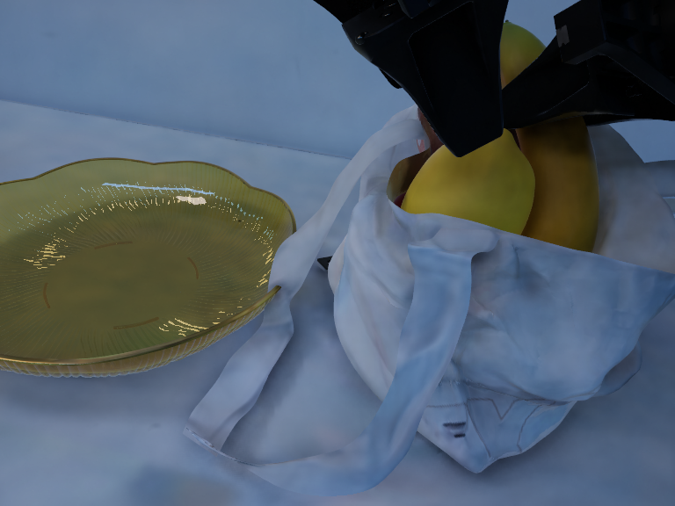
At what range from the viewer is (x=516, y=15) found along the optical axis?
0.515 metres

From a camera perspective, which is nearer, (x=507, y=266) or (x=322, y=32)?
(x=507, y=266)

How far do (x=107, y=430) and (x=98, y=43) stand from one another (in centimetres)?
47.0

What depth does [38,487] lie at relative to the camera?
0.270 m

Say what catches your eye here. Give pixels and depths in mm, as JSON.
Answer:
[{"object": "white cloth bag", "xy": [408, 307], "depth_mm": 254}]

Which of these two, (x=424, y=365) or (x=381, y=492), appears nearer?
(x=424, y=365)

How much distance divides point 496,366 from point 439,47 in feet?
0.459

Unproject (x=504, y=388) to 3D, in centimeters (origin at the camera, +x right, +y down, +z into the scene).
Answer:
(7.9, 6.4, 26.8)

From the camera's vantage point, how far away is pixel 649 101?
28.7cm

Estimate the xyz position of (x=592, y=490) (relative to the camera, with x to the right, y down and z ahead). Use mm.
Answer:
(132, 123, 294)

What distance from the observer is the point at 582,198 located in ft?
0.935

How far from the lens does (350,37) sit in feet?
0.608

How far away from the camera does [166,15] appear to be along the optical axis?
58.4 cm

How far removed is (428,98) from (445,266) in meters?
0.065

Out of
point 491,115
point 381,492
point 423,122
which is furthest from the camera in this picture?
point 423,122

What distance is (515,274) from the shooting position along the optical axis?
24.7 centimetres

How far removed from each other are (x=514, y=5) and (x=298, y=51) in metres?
0.209

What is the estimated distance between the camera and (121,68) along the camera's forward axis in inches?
24.61
